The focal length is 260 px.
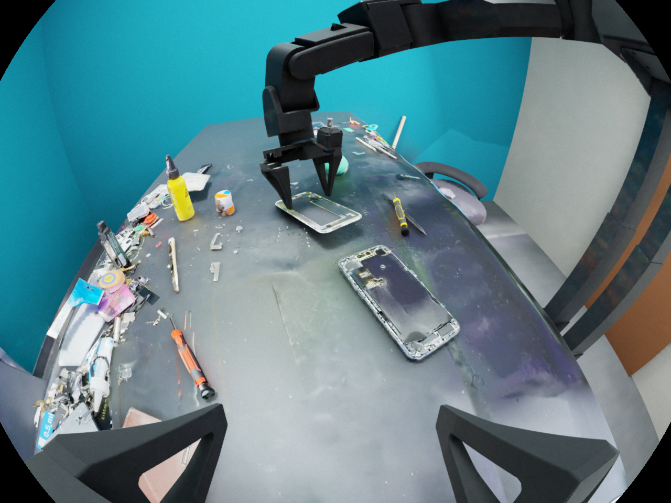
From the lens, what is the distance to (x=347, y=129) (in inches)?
34.16

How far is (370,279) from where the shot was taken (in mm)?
319

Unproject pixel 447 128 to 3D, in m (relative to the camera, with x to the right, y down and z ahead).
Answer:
(0.799, -0.877, 1.581)

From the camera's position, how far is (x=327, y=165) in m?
0.534

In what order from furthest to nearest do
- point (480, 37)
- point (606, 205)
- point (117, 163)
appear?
point (117, 163)
point (606, 205)
point (480, 37)

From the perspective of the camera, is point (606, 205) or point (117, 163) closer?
point (606, 205)

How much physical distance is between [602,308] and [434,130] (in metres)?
1.614

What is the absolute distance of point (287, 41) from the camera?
1072 millimetres

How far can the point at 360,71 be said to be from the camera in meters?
1.258

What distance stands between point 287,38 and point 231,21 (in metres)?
0.335

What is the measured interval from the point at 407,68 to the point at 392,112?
0.309 m

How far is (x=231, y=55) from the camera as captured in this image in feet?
3.467

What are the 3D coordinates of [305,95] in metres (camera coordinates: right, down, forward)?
(-0.045, -0.235, 0.340)

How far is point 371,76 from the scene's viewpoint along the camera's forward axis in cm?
128.6

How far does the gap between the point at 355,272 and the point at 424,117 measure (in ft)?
5.269

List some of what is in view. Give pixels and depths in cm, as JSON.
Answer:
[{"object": "pink packet", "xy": [106, 312], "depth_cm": 25.7}, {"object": "nozzle tube", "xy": [100, 369], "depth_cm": 19.3}, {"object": "phone screen assembly", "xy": [313, 209], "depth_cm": 42.2}]

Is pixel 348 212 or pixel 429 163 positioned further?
pixel 429 163

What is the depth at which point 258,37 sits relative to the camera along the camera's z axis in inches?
40.26
